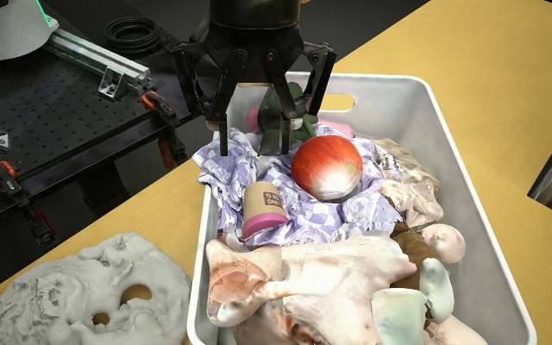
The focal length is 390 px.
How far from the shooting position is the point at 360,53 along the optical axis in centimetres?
89.4

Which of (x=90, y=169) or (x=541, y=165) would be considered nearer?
(x=90, y=169)

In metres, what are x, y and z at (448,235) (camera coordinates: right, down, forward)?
(0.161, 0.059, 0.363)

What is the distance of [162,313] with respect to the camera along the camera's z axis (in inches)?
17.76

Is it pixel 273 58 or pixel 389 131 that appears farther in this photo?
pixel 389 131

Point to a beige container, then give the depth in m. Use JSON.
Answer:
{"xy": [254, 197], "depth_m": 0.399}

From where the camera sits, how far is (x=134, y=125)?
700mm

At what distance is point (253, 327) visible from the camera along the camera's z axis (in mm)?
377

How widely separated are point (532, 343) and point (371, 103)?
1.218 ft

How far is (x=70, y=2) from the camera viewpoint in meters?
0.999

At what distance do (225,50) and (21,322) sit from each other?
1.234 feet

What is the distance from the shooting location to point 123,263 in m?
0.465

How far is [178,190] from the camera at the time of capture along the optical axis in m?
0.608

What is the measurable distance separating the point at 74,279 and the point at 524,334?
0.448 metres

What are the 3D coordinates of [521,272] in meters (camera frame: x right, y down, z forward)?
(0.344, 0.141, 0.543)

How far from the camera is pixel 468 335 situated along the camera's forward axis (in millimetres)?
339

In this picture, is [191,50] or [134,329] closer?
[191,50]

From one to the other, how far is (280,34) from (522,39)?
92.6 centimetres
